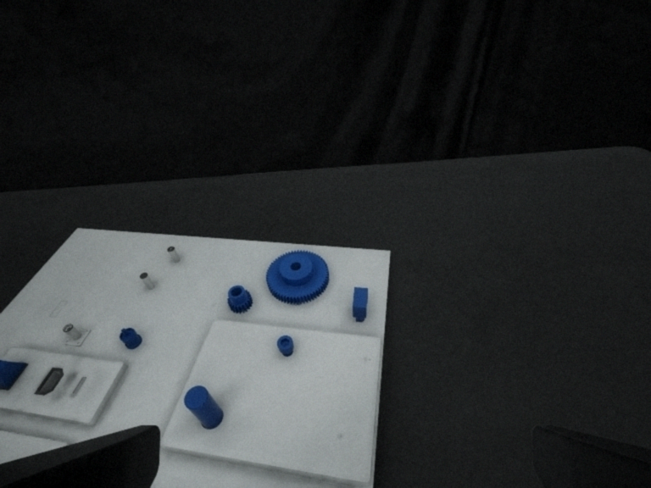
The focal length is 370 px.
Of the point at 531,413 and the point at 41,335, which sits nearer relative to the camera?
the point at 531,413

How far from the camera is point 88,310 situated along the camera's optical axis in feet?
1.218

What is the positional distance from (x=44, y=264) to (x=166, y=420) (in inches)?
10.27

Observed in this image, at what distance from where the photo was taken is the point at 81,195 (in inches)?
20.64

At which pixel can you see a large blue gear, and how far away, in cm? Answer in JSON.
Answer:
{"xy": [284, 281], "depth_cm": 36.2}

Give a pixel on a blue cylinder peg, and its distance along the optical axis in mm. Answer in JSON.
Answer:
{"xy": [208, 410], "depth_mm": 254}

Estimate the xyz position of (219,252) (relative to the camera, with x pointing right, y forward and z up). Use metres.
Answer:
(-0.118, 0.414, -0.009)

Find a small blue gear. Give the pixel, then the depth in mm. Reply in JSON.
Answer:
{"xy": [236, 301], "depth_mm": 345}

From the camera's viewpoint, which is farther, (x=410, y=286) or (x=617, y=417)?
(x=410, y=286)

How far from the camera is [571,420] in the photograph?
0.899ft

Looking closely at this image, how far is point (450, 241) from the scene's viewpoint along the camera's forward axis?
40.8 cm

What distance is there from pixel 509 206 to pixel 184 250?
381 millimetres

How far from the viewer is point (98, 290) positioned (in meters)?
0.389

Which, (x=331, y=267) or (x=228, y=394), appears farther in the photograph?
(x=331, y=267)

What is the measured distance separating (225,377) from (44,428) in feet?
0.482

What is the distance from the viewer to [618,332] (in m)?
0.319

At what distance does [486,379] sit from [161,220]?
40.3cm

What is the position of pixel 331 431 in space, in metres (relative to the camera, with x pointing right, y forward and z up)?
(0.004, 0.262, -0.132)

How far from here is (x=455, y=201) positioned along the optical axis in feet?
1.486

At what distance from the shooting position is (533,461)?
85mm
